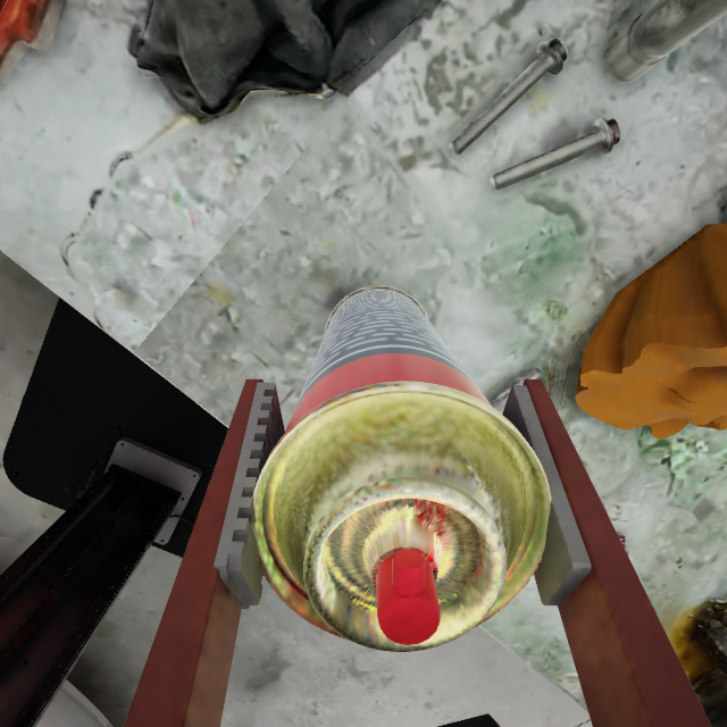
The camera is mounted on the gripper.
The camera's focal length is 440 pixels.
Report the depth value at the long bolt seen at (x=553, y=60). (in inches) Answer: 8.4
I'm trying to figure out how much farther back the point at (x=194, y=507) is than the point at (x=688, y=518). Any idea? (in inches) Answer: 24.4
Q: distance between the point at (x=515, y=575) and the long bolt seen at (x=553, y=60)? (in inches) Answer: 9.2
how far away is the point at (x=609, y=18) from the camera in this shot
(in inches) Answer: 8.6
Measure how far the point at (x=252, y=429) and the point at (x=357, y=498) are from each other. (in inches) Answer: 1.3
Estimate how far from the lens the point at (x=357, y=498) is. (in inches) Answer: 2.6
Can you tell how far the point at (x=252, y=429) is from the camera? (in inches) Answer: 3.5
